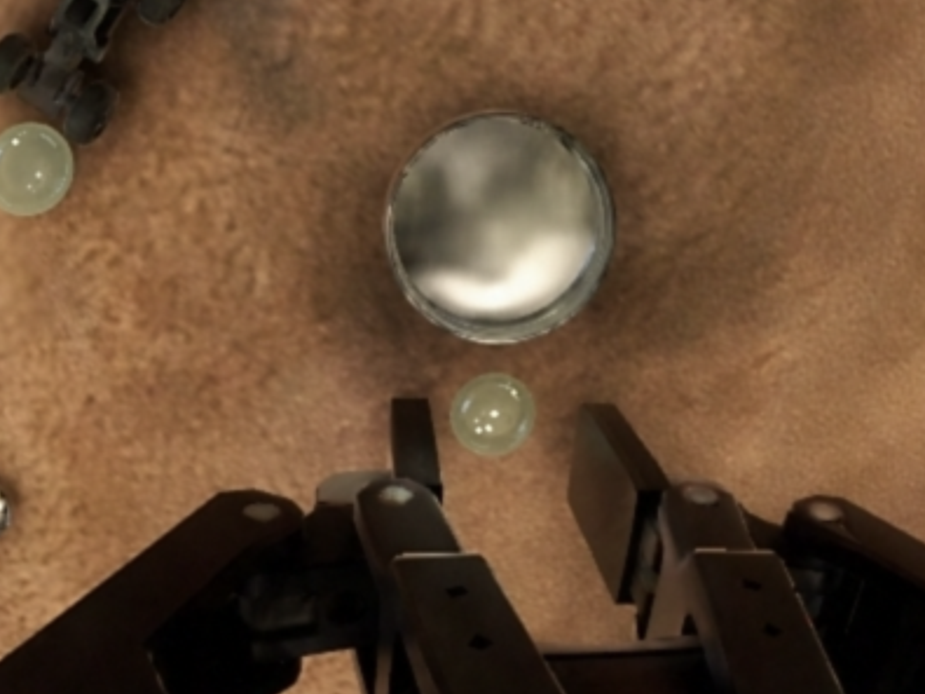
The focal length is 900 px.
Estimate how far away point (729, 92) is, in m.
0.162
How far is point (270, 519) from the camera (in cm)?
11.5
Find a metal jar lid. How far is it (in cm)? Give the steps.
Position in the image: (516, 223)
Edges: (381, 227), (615, 227)
Size in the image = 615 - 381 = 234 px
Real size: about 4.3 cm
Depth = focal length * real size / size in the image = 900 * 4.3 / 234 = 16.5 cm
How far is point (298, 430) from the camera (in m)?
0.182
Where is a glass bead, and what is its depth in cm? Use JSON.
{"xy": [495, 423], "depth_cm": 17.1}
